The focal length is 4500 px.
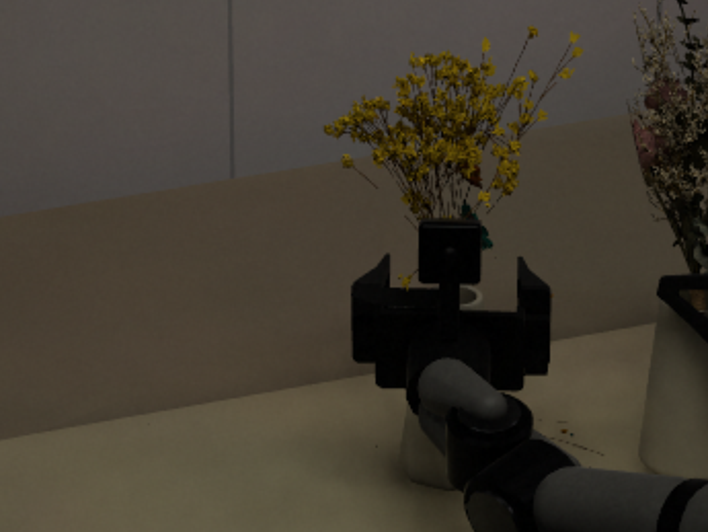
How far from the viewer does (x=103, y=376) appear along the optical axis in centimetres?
335.0

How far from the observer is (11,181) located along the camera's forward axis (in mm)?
3686

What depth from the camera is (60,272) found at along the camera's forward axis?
3.520 meters

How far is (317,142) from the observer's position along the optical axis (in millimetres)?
3772

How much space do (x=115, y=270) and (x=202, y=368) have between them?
19.1cm

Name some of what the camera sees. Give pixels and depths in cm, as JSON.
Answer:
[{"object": "yellow flower bouquet", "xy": [462, 150], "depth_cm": 311.0}, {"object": "white flower bouquet", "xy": [665, 148], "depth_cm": 318.5}]

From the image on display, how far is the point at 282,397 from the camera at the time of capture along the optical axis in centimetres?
331.5

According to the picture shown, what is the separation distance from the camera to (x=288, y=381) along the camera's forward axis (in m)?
3.343

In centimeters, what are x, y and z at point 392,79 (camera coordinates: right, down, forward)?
(3.3, -15.6, 377.3)

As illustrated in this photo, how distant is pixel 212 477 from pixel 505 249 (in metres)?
0.451

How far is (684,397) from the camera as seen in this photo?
3.168 meters

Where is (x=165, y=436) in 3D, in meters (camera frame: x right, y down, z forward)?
(-0.137, 0.123, 3.257)

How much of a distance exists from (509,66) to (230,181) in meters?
0.284

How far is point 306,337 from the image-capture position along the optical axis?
341.0 centimetres

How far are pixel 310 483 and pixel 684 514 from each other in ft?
1.488
